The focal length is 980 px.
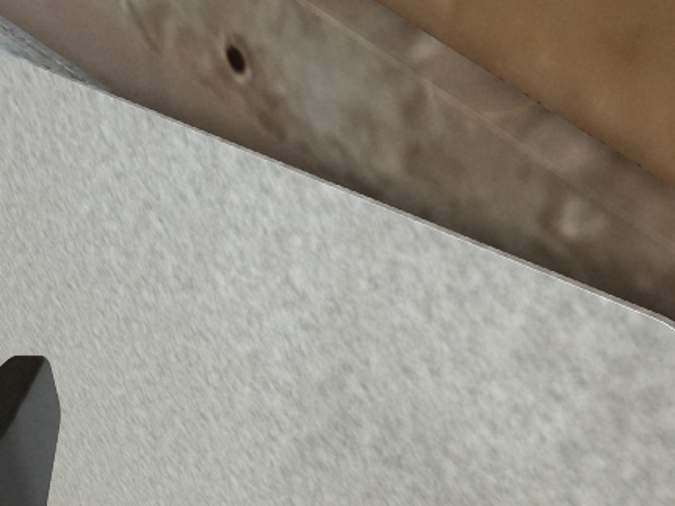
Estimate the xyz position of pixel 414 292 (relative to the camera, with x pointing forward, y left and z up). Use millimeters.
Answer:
(148, -12, -6)

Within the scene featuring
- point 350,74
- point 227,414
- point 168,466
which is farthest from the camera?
point 168,466

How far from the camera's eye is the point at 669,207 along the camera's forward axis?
135 mm

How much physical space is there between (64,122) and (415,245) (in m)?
0.115

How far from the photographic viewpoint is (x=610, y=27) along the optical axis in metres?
0.137

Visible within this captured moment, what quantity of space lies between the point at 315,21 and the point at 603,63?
0.171ft

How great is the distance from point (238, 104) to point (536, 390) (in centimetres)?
9.4

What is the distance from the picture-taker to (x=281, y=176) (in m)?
0.164

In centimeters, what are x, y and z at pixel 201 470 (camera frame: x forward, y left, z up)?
(25.2, 3.5, -5.7)

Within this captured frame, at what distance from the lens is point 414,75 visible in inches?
6.15

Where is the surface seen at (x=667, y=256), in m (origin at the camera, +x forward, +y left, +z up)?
(0.131, -0.044, 0.000)

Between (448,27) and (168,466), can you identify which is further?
(168,466)

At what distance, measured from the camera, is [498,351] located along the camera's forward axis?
13.8 centimetres

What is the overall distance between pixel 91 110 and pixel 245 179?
5.6cm

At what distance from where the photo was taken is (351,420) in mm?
179

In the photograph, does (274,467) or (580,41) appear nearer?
(580,41)

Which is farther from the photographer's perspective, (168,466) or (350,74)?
(168,466)

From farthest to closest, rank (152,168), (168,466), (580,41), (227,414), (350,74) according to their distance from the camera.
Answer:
(168,466)
(227,414)
(152,168)
(350,74)
(580,41)

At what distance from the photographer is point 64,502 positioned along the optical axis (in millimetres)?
388

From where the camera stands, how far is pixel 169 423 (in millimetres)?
255

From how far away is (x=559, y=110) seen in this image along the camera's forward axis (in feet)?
0.491

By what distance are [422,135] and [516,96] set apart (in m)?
0.016

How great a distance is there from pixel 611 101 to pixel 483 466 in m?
0.058
